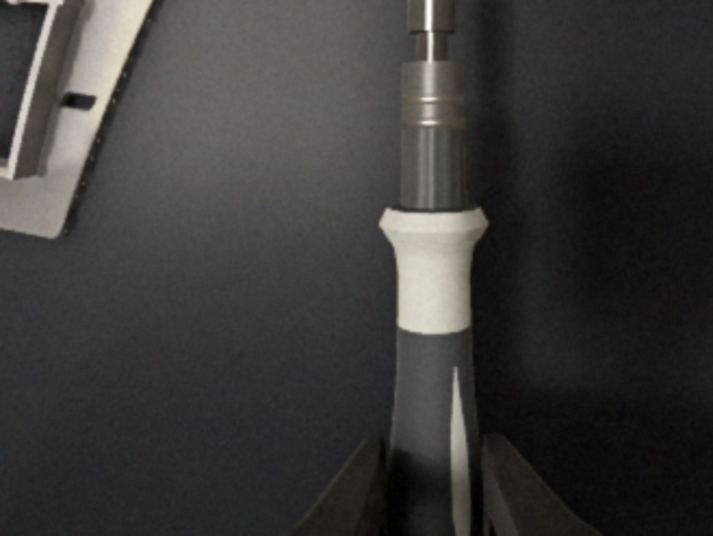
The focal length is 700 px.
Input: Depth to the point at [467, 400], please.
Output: Depth: 10.5 cm.
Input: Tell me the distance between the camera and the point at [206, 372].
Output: I'd estimate 15.9 cm.
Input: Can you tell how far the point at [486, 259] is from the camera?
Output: It's 14.7 cm away.
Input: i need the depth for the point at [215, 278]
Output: The point at [215, 278] sits about 15.4 cm away.
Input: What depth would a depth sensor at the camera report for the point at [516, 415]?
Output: Its depth is about 15.3 cm.
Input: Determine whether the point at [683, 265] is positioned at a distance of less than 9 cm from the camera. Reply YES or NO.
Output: NO
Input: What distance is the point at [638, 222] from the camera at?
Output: 14.2 cm or so.
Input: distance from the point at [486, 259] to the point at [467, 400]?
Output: approx 4.9 cm
